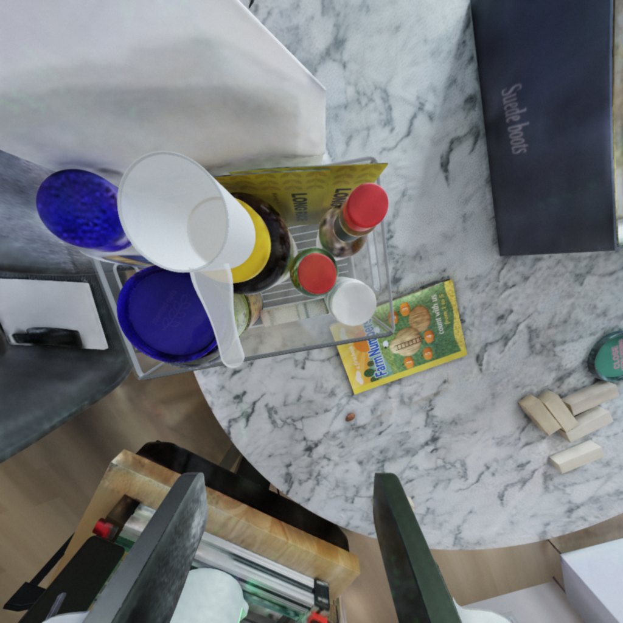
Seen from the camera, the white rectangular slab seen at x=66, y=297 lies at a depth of 57.9 cm.
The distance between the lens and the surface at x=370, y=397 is 34.4 cm.
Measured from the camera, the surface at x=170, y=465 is 45.6 cm away.
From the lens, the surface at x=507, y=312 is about 31.5 cm away.
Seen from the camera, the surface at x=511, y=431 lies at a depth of 36.0 cm.
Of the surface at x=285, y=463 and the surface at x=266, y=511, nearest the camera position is the surface at x=285, y=463.
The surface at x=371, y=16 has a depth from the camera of 23.9 cm.
